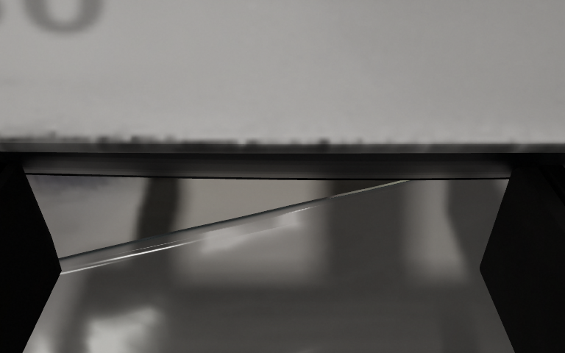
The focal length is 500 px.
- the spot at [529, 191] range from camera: 84 millimeters
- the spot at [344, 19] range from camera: 72 millimeters
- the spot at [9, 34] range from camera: 71 millimeters
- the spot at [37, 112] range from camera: 70 millimeters
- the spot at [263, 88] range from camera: 72 millimeters
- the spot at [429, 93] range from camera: 72 millimeters
